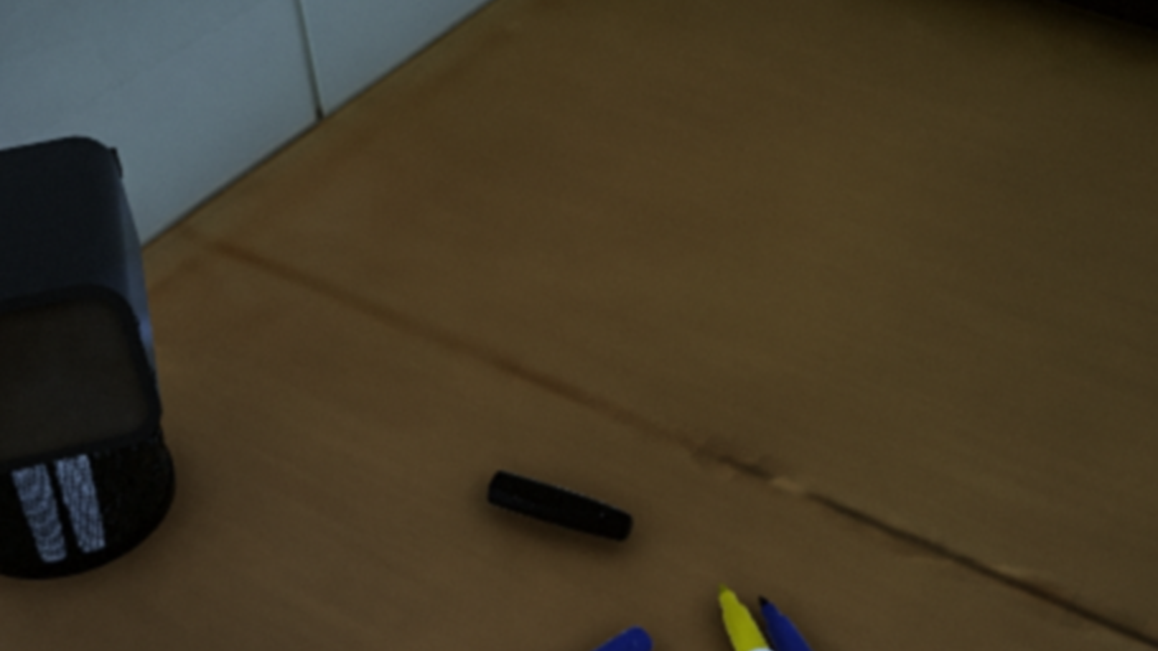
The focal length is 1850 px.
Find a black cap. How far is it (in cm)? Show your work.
Pixel: (556, 507)
Opposite edges: (488, 486), (632, 528)
Size in pixels = √((632 − 488)² + (528 − 486)²) = 150 px
Actual size ≈ 5.5 cm
Depth = focal length × actual size / size in pixels = 1850 × 5.5 / 150 = 67.8 cm
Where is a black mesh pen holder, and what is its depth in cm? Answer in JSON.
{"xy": [151, 474], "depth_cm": 68.8}
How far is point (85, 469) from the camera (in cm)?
62.8
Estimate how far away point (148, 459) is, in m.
0.655
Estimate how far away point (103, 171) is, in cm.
50.0
